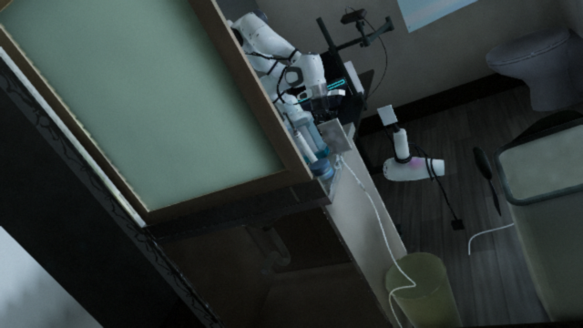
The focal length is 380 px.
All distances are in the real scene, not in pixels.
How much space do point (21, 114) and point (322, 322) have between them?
2.118 metres

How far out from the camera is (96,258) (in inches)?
96.01

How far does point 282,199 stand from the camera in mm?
1371

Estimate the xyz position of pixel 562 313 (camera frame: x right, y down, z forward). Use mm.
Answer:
(945, 522, 1328)

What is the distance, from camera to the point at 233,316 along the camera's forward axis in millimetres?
2005

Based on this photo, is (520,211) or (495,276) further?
(495,276)

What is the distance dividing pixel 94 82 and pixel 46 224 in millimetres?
1348

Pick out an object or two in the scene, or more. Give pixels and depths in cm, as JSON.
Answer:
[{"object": "blue round jar", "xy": [323, 165], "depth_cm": 138.6}]

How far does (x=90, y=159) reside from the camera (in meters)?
1.570

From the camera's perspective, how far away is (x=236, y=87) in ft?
3.865

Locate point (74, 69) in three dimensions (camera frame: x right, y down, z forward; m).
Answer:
(-0.752, -0.326, 1.319)

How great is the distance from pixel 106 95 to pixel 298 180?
29.14 inches

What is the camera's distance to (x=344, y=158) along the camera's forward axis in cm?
154.1

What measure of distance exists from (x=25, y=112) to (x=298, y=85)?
108.6 centimetres

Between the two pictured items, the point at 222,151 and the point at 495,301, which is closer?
the point at 222,151

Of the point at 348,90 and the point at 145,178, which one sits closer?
the point at 145,178

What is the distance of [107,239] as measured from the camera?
2.542 metres

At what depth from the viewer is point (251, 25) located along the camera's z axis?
164.2 centimetres
